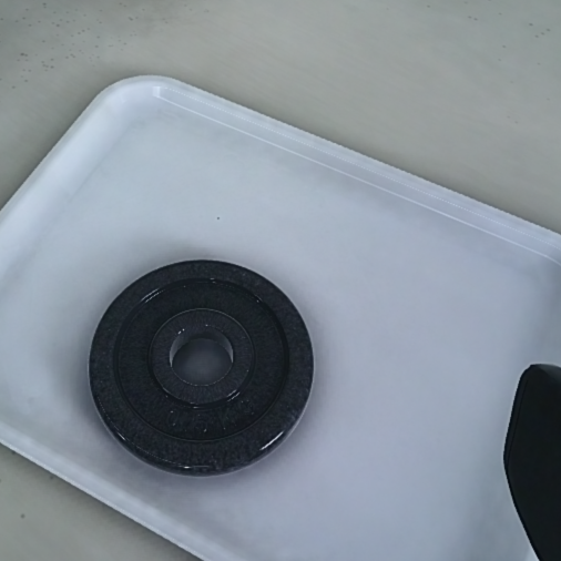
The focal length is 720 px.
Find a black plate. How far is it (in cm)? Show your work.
Position in the image: (123, 361)
Opposite edges: (122, 446), (280, 288)
Size in pixels = √((280 − 122)² + (446 − 288)²) = 223 px
Real size ≈ 9.1 cm
Distance = focal length × real size / size in pixels = 720 × 9.1 / 223 = 29.4 cm
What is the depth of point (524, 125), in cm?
38.4
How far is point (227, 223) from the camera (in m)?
0.345
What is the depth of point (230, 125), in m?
0.371
